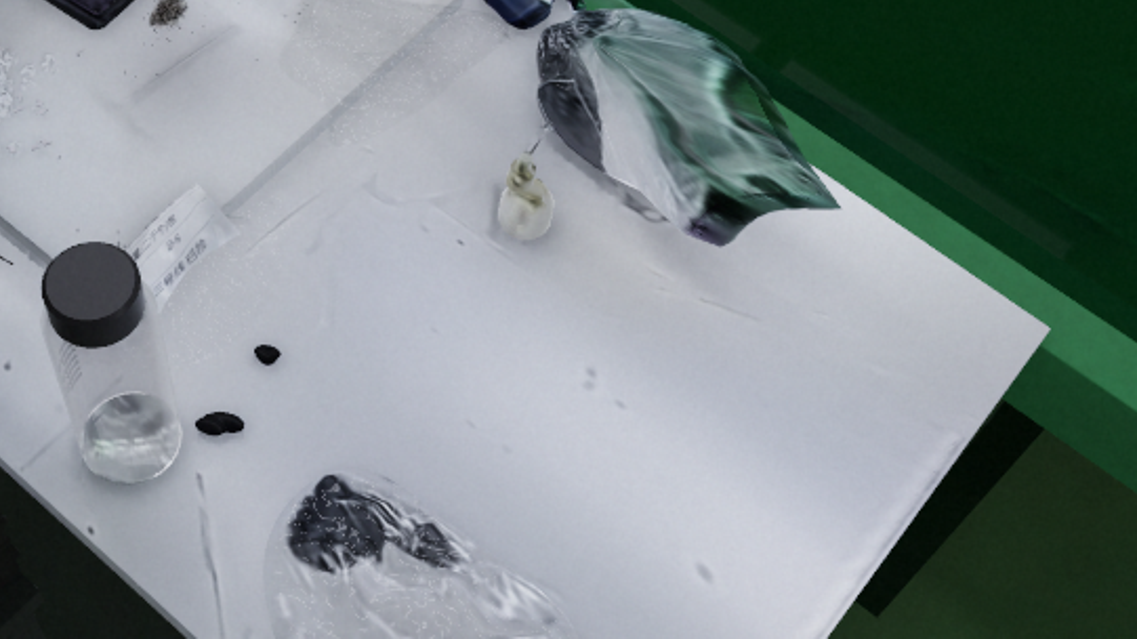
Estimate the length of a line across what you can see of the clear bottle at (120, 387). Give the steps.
Real size ≈ 6.8 cm
Edges: (65, 403), (170, 373)
Size in the image = √((170 − 65)² + (403 − 373)²) = 109 px
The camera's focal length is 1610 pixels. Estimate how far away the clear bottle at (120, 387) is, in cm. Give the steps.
Distance = focal length × real size ÷ size in the image = 1610 × 6.8 ÷ 109 = 100.4 cm
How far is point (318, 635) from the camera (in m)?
1.075
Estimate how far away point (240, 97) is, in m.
1.291
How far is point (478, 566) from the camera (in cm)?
110.9
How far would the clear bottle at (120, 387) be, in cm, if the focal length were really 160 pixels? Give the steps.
Distance = focal length × real size ÷ size in the image = 160 × 6.8 ÷ 109 = 10.0 cm
